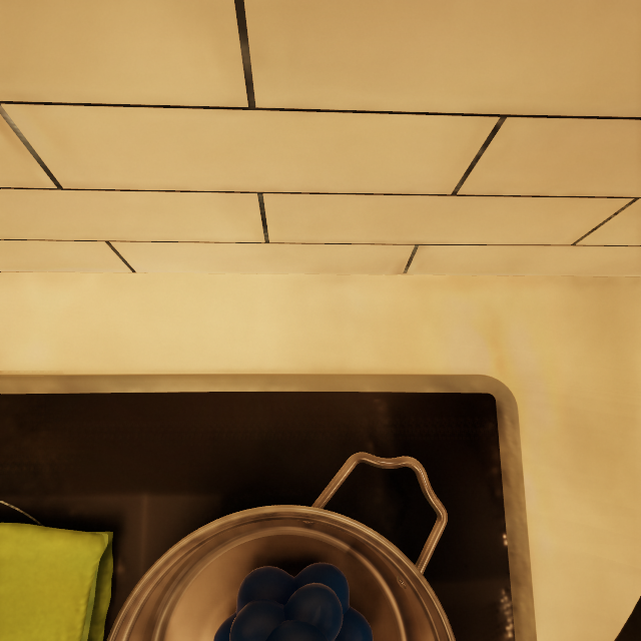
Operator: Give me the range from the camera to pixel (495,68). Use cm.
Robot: ~10.1 centimeters
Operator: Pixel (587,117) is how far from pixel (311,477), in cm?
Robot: ~13.7 centimeters
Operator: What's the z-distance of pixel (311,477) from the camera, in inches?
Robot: ~7.8 inches
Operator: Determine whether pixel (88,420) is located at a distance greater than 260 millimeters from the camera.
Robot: No
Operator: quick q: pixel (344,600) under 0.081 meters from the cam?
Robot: No
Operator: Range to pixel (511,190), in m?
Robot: ~0.149 meters
